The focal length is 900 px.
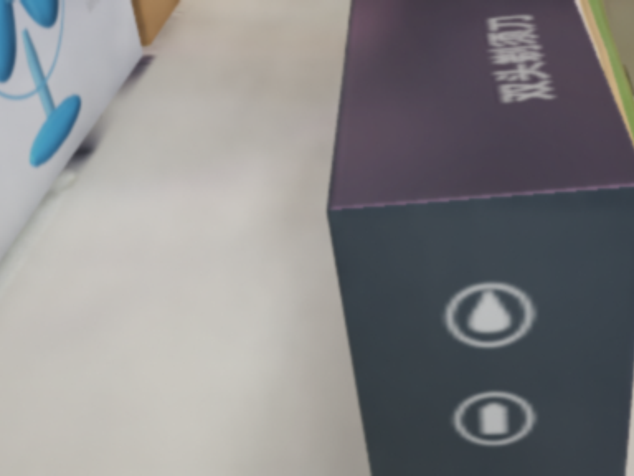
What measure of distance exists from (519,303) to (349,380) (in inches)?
5.50

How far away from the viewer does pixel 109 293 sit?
300mm

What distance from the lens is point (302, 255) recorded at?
0.30 meters

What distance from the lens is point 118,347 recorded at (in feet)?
0.91

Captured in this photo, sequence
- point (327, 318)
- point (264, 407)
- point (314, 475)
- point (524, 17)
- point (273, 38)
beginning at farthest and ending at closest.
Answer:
1. point (273, 38)
2. point (327, 318)
3. point (264, 407)
4. point (314, 475)
5. point (524, 17)

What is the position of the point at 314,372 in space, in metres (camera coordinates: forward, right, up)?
(0.258, -0.001, -0.039)

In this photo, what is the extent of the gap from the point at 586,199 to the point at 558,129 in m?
0.01

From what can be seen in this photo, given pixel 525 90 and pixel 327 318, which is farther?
pixel 327 318

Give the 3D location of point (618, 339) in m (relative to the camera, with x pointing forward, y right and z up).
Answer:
(0.121, 0.041, -0.014)

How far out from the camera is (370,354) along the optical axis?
127mm

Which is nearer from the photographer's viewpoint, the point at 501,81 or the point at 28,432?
the point at 501,81

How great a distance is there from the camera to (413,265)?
0.12 meters

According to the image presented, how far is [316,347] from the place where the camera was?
0.27 m

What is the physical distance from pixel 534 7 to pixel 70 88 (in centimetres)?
26.7

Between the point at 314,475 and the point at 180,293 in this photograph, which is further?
the point at 180,293

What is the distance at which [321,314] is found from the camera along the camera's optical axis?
27.9 centimetres

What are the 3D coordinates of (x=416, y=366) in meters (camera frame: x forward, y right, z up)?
(0.127, 0.014, -0.018)

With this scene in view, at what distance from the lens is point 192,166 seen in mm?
363

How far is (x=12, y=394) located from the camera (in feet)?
0.87

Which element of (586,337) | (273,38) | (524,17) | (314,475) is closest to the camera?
(586,337)

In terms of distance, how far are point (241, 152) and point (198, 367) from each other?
125 mm

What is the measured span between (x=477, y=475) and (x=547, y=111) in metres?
0.06

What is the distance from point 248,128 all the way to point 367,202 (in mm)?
277
